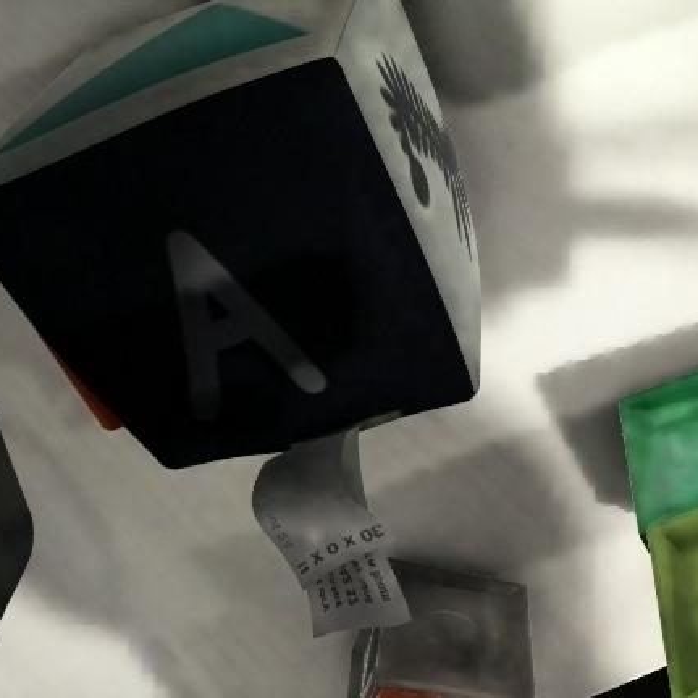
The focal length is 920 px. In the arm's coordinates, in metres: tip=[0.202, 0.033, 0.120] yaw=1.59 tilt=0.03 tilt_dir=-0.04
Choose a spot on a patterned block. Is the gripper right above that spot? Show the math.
Patterned block: pixel (175, 199)
Going straight down, the gripper lands at: (444, 31)
Offset right in the picture ≈ -0.045 m
Offset up in the picture ≈ -0.005 m
Picture right, in the arm's axes = (cos(yaw), sin(yaw)) = (cos(1.59), sin(1.59)) = (-0.019, 1.000)
Picture up, in the arm's axes = (-sin(yaw), cos(yaw)) = (-1.000, -0.019)
Move = offset right × picture right + offset up × picture up = -0.045 × (-0.019, 1.000) + (-0.005) × (-1.000, -0.019) = (0.006, -0.045) m
New position = tip + move = (0.202, 0.033) + (0.006, -0.045) = (0.208, -0.012) m
Length of the move = √(0.006² + (-0.045)²) = 0.045 m
Lined up (within 0.02 m)? 0.045 ≥ 0.02, so no
